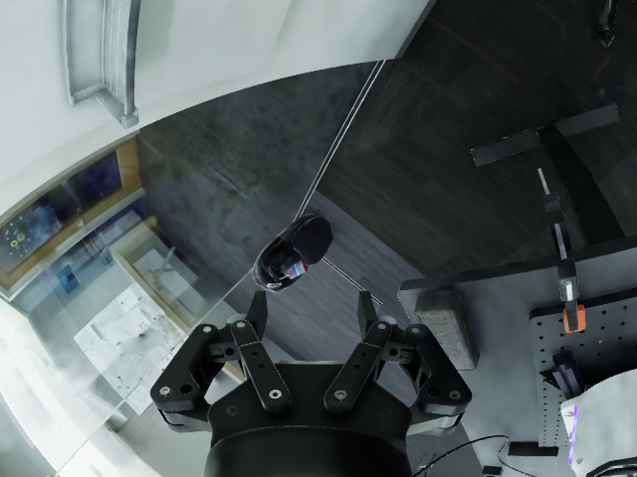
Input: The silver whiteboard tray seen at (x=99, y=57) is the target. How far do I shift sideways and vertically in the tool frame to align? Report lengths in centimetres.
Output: left 17.0 centimetres, up 19.6 centimetres
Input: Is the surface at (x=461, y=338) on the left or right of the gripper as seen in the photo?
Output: right
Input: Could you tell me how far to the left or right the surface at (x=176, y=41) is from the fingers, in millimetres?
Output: left 133 millimetres
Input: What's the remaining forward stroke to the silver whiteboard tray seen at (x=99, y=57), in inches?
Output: 0.4 inches
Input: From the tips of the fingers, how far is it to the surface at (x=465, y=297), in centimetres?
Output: 18.7 centimetres
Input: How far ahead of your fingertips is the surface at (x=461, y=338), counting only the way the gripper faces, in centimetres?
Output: 5.1 centimetres
